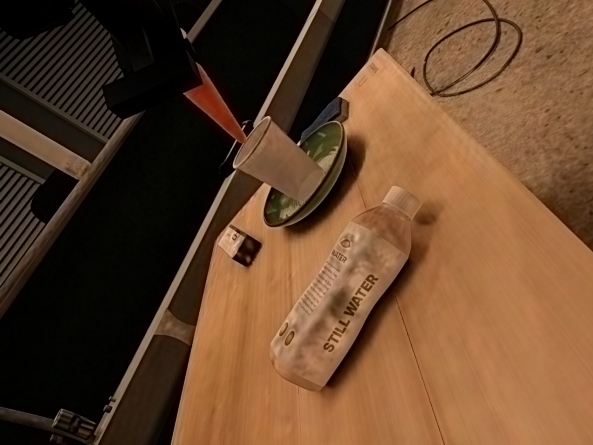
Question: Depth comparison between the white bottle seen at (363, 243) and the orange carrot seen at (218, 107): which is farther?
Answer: The orange carrot.

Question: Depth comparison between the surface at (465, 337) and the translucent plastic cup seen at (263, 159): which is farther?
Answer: The translucent plastic cup seen at (263, 159).

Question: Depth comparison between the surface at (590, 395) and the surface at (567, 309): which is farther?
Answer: The surface at (567, 309).

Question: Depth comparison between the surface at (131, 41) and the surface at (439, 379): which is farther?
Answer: The surface at (131, 41).

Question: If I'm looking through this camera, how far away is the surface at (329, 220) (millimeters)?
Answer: Roughly 590 millimetres.

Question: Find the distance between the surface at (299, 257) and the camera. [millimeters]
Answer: Roughly 603 millimetres.

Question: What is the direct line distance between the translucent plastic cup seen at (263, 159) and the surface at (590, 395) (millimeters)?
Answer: Roughly 473 millimetres.

